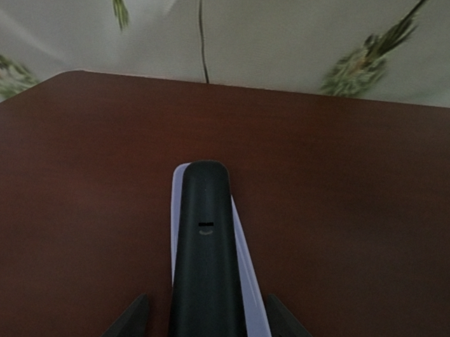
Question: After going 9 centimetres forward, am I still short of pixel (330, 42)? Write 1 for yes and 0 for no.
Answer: 1

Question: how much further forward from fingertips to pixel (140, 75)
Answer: 273 millimetres

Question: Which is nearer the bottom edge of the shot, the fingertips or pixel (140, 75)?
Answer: The fingertips

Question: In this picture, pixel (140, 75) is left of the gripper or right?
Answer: Left

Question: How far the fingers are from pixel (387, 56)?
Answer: 348 millimetres

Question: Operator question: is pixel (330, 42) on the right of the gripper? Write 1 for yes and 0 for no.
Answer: 1

